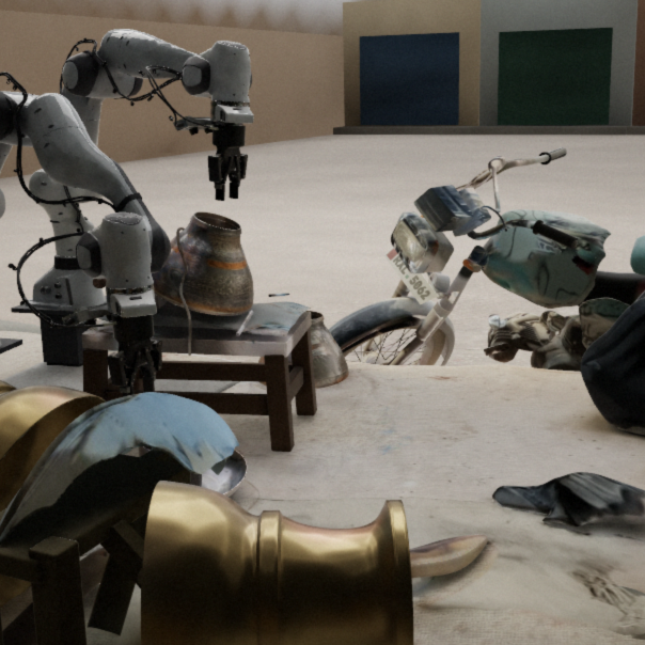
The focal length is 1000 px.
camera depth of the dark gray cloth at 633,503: 1.75 metres
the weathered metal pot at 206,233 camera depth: 2.19 metres
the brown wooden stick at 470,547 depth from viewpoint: 1.72 metres
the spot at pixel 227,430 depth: 1.49 metres
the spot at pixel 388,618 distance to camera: 1.08 metres
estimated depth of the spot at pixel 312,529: 1.16 metres
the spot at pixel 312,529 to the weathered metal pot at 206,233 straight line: 1.14 metres
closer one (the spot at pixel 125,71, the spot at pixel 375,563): The spot at pixel 375,563
